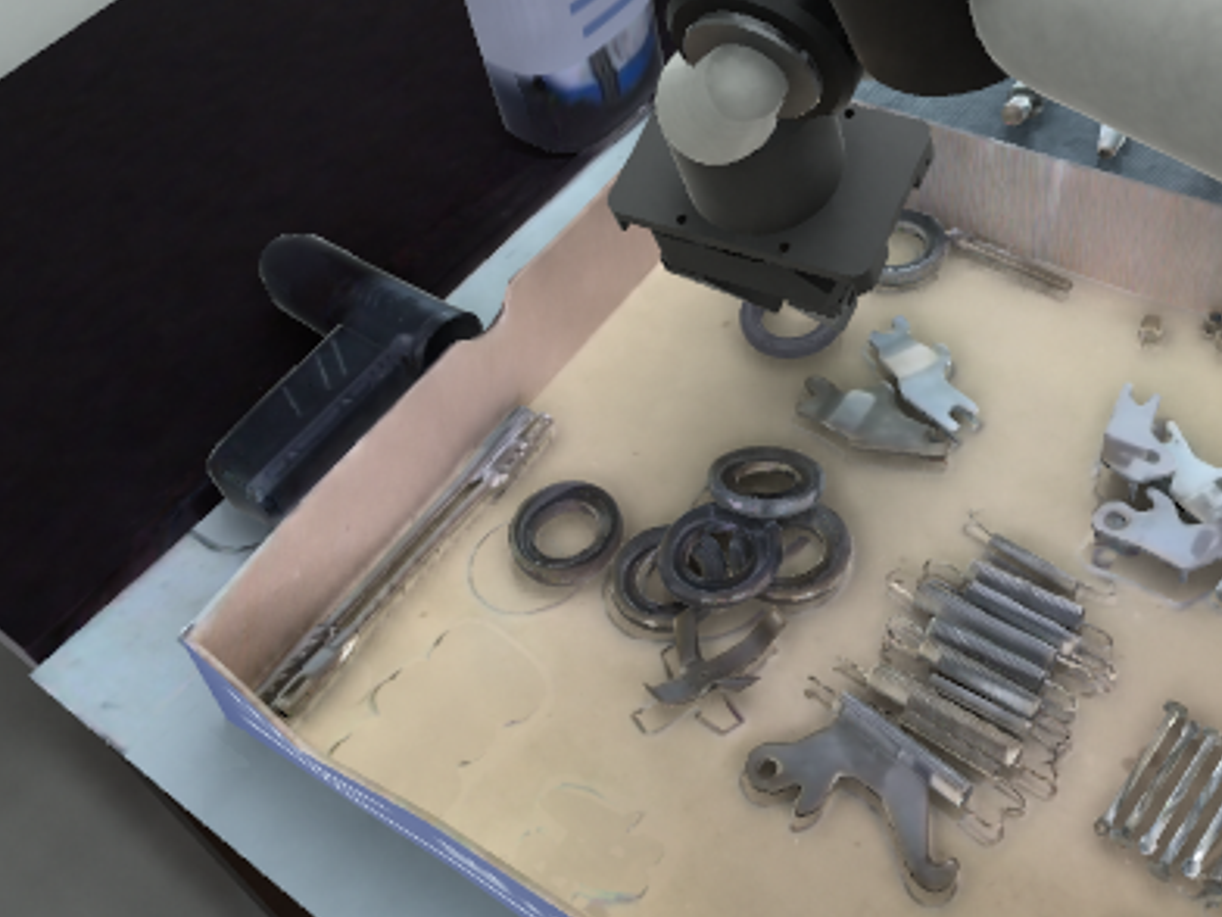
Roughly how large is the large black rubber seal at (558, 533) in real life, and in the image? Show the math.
Physical size ≈ 4.5 cm
Opposite edges: (508, 533), (623, 533)
Size in pixels = 623 − 508 = 115 px
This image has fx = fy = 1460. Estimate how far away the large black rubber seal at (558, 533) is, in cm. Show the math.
Distance = focal length × physical size ÷ size in pixels = 1460 × 4.5 ÷ 115 = 57.1 cm
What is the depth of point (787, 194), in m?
0.484
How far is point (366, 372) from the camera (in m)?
0.607
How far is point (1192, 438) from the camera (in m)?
0.558
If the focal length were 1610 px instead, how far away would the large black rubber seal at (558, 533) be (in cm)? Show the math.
Distance = focal length × physical size ÷ size in pixels = 1610 × 4.5 ÷ 115 = 63.0 cm
